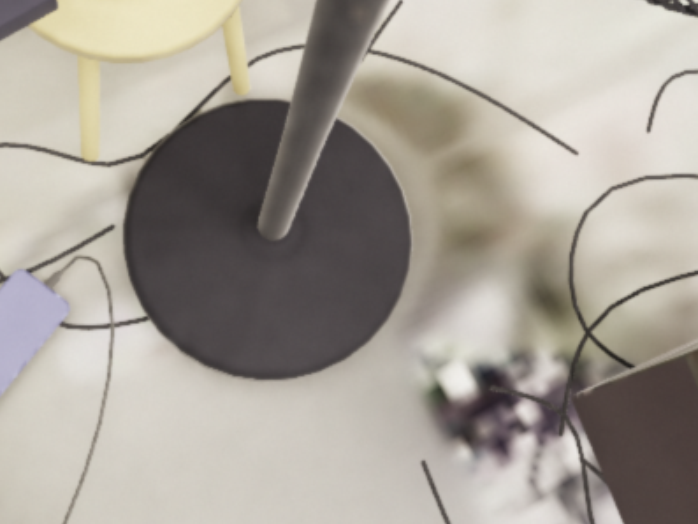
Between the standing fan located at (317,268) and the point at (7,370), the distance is 0.38 meters.
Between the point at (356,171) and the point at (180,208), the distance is 0.22 meters.
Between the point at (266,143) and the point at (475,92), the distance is 0.30 meters.
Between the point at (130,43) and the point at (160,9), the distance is 0.05 meters.
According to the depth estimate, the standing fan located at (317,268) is 1.46 meters from the camera.
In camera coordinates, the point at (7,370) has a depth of 1.43 meters.
